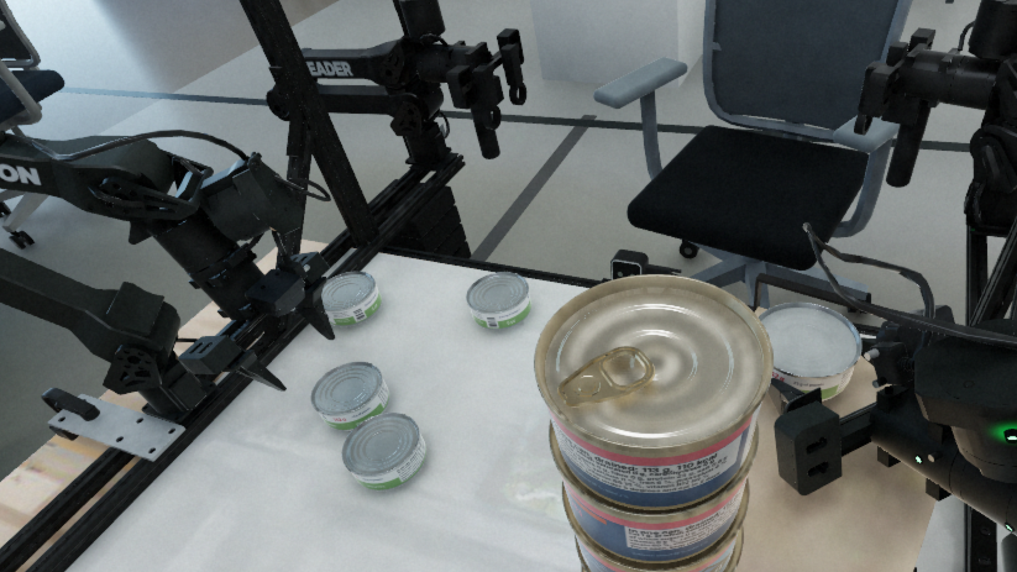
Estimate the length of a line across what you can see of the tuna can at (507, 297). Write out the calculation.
Real size ≈ 8.1 cm
Edges: (470, 310), (528, 291)
Apparent size = sqrt((528 - 470)^2 + (310 - 291)^2) = 61 px
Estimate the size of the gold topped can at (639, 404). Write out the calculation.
Real size ≈ 9.3 cm
Edges: (610, 501), (680, 276)
Apparent size = sqrt((680 - 610)^2 + (501 - 276)^2) = 236 px
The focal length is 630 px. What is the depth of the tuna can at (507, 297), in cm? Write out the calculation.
Depth = focal length * real size / apparent size = 630 * 8.1 / 61 = 83.7 cm
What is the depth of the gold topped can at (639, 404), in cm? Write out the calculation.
Depth = focal length * real size / apparent size = 630 * 9.3 / 236 = 24.8 cm
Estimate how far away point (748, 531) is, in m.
0.454
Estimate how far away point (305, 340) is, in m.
0.875
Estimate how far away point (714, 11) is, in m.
1.625
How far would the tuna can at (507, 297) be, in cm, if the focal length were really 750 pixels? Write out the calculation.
Depth = focal length * real size / apparent size = 750 * 8.1 / 61 = 99.6 cm
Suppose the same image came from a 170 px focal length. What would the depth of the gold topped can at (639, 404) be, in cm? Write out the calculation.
Depth = focal length * real size / apparent size = 170 * 9.3 / 236 = 6.7 cm
